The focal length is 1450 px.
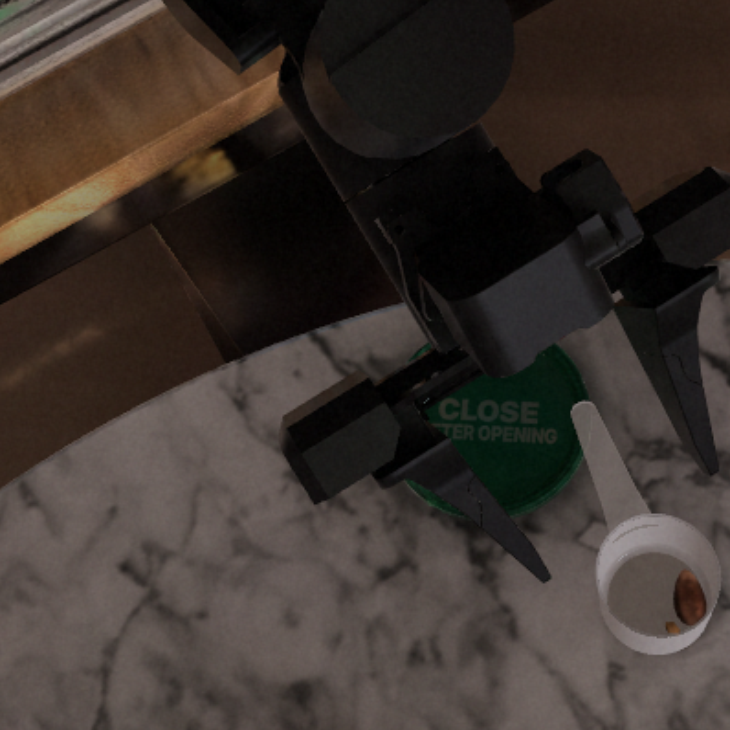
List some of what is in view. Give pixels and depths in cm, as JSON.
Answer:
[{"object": "translucent white plastic scoop", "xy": [624, 586], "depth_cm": 58.3}]

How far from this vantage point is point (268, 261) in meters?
0.96

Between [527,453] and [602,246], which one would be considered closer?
[602,246]

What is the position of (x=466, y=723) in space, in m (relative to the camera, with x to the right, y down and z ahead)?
(0.041, 0.142, 0.577)

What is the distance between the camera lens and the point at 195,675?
60.1cm

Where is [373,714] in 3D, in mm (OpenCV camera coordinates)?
(4, 140, 584)

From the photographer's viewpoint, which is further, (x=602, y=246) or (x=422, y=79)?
(x=602, y=246)

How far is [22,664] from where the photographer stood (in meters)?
0.61

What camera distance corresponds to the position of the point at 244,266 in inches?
37.27

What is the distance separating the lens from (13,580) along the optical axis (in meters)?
0.63

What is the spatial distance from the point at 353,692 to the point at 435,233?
20.4cm

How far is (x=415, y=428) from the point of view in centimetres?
50.5

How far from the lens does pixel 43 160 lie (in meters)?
0.73

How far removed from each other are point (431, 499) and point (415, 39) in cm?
23.8

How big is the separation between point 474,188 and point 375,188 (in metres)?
0.03

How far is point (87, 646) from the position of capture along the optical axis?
613 millimetres

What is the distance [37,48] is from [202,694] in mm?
331

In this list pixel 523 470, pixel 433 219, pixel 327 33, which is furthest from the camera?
pixel 523 470
